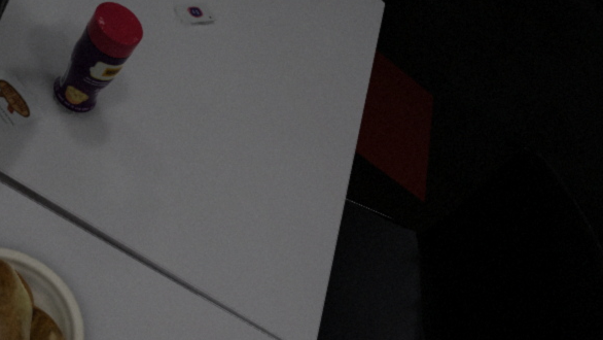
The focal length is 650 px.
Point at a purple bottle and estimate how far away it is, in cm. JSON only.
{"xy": [83, 77], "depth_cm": 64.2}
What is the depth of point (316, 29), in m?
1.020
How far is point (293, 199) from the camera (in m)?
0.831
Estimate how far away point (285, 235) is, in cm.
79.6
